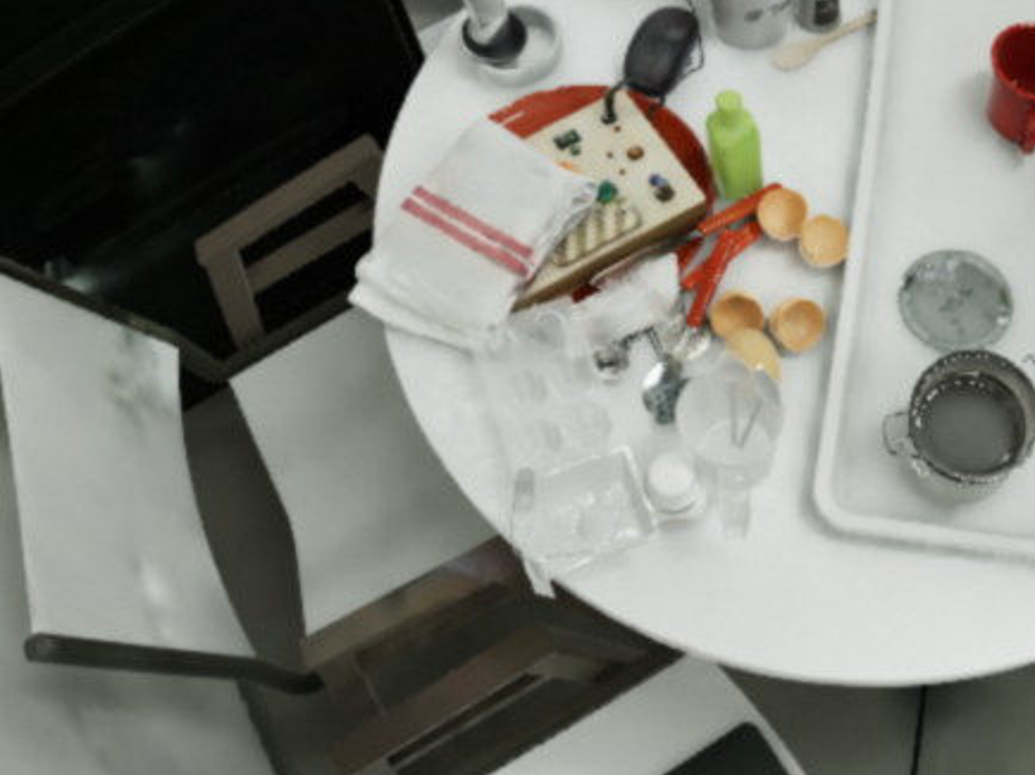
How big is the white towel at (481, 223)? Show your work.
Real size: about 19.4 cm
Edge pixels: (404, 330), (536, 150)
Apparent size = sqrt((536 - 404)^2 + (330 - 150)^2) = 223 px
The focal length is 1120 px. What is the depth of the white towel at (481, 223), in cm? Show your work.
Depth = focal length * real size / apparent size = 1120 * 19.4 / 223 = 97.4 cm
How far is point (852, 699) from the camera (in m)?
1.541
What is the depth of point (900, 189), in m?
0.967
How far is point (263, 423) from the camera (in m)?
1.359
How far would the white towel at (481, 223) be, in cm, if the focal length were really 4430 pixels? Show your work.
Depth = focal length * real size / apparent size = 4430 * 19.4 / 223 = 385.4 cm
